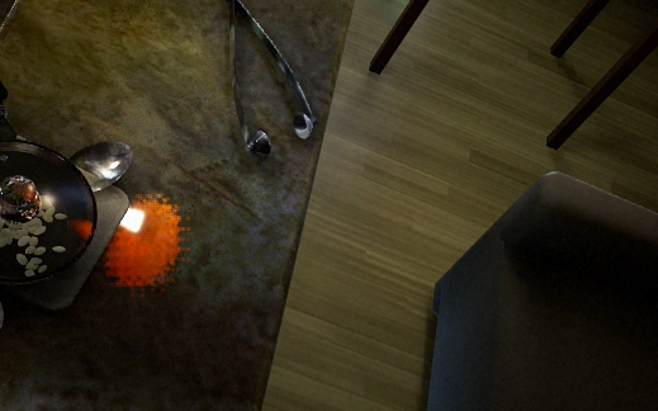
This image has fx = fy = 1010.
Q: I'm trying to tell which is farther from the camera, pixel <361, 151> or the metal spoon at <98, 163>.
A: Pixel <361, 151>.
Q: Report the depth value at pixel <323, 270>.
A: 2.74 metres.
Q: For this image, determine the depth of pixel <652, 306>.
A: 2.51 metres.
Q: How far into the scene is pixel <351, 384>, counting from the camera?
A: 2.58 metres.
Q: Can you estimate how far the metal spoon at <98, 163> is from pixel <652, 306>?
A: 1.64 metres.
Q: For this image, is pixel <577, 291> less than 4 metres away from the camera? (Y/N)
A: Y.
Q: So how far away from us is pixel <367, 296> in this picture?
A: 2.75 metres.
